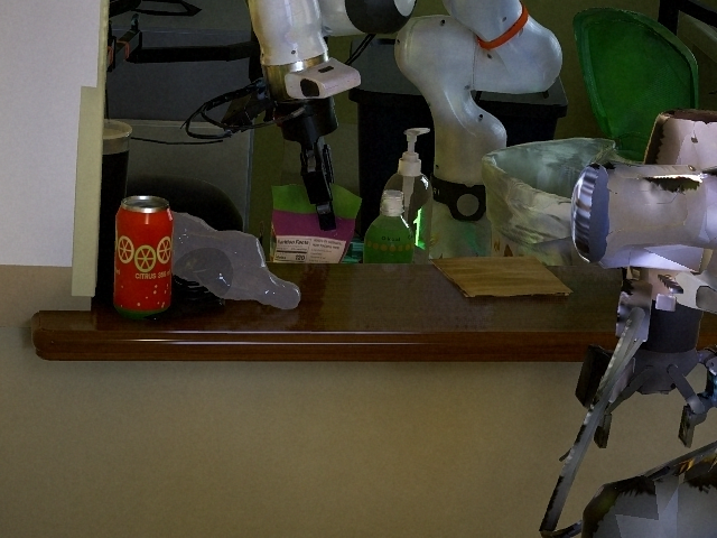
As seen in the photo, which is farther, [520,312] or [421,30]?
[421,30]

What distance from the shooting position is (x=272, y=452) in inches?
121.52

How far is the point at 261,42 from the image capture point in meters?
3.29

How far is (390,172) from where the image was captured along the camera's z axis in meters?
4.26

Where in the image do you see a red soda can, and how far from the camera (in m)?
(133, 232), 2.947 m

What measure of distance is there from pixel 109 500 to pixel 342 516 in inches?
11.06

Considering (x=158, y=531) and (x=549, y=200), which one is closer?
(x=158, y=531)

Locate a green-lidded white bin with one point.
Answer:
(620, 56)

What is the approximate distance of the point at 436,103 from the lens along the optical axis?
3.97 meters

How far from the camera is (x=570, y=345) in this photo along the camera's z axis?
3.02m

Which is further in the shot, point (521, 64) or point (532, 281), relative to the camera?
point (521, 64)

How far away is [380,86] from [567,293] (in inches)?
47.40

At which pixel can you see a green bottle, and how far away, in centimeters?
[379,240], 337.9 centimeters

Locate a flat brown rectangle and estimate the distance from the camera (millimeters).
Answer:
(528, 281), 3190 millimeters

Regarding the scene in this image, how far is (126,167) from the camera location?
10.068 feet

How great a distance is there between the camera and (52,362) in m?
3.02

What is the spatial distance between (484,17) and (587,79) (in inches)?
10.20

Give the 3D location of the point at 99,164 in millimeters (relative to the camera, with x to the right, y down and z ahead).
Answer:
(-296, -119, 2955)

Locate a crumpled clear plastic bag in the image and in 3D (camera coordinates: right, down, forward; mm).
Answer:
[247, 278], at (-130, 11, 3018)

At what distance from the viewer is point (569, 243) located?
11.279 ft

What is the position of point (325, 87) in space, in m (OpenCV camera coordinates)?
(-0.041, -0.226, 3.244)

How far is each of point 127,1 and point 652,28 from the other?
2.462 ft
